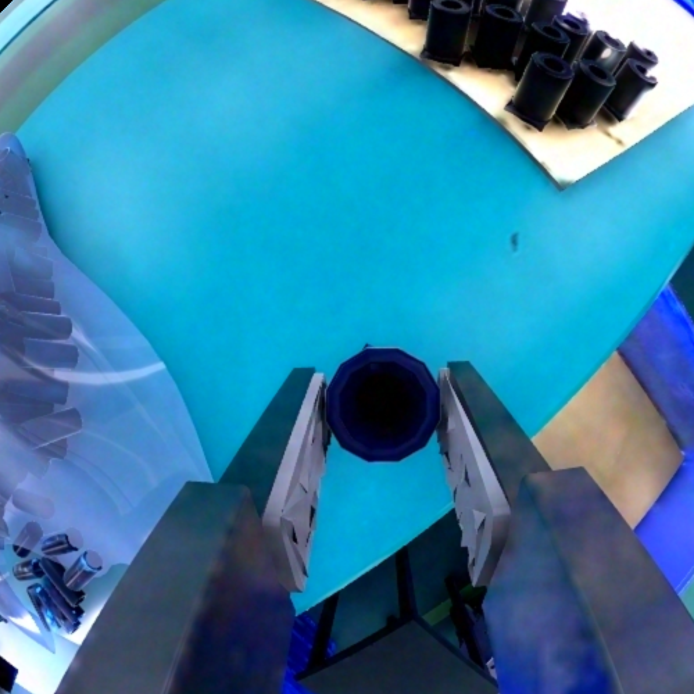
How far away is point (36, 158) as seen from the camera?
0.167m

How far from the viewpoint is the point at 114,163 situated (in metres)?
0.153

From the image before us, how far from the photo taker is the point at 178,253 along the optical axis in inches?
5.50

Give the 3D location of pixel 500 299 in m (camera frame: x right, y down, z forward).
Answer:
(0.057, -0.019, 0.124)

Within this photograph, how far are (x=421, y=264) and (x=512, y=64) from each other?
0.425ft

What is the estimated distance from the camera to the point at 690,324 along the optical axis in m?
0.310

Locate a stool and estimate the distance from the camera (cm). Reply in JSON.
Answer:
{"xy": [415, 678], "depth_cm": 38.2}

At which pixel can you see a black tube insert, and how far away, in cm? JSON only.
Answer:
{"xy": [52, 571], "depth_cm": 11.8}

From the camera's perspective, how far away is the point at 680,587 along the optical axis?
0.264 meters

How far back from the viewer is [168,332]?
136 millimetres

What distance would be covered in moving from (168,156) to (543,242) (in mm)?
180

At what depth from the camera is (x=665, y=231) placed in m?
0.120

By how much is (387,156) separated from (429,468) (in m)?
0.126

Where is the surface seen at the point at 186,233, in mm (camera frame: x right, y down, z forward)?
(-70, -50, 140)

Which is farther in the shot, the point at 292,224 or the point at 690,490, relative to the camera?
the point at 690,490

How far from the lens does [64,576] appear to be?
11.6 cm

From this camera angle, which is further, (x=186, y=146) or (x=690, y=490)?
(x=690, y=490)

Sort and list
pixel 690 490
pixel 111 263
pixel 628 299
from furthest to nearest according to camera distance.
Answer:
1. pixel 690 490
2. pixel 111 263
3. pixel 628 299

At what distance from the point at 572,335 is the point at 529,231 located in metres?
0.045
